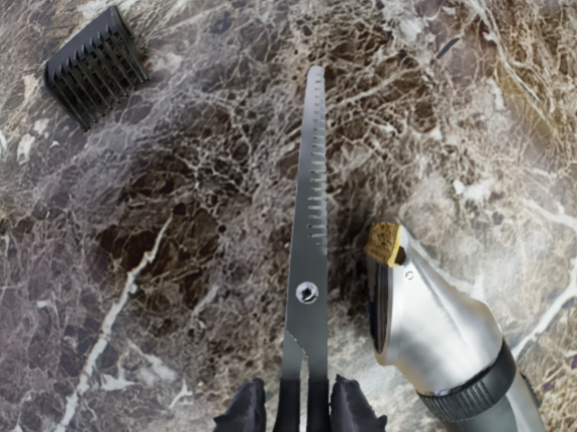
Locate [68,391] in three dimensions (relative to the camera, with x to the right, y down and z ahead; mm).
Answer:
(-119, 90, 162)

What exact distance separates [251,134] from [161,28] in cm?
7.4

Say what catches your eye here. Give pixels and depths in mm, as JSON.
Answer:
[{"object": "black clipper guard comb", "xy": [95, 32], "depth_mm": 153}]

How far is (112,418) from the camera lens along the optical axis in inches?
6.30

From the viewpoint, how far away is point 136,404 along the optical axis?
0.159 m

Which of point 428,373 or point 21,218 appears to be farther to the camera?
point 21,218

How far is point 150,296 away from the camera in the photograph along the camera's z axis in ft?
0.522

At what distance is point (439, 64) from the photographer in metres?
0.151

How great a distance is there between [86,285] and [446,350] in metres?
0.158

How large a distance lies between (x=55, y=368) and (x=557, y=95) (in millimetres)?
292

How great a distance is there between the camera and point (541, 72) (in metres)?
0.147

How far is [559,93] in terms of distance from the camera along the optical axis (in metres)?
0.145

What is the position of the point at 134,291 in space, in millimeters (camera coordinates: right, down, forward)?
(-70, 33, 160)

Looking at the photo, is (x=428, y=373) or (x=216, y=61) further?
(x=216, y=61)

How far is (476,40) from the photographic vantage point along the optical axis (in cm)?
15.0

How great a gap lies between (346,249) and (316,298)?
0.056m

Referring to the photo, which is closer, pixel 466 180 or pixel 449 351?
pixel 449 351

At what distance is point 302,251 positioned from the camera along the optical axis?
102 millimetres
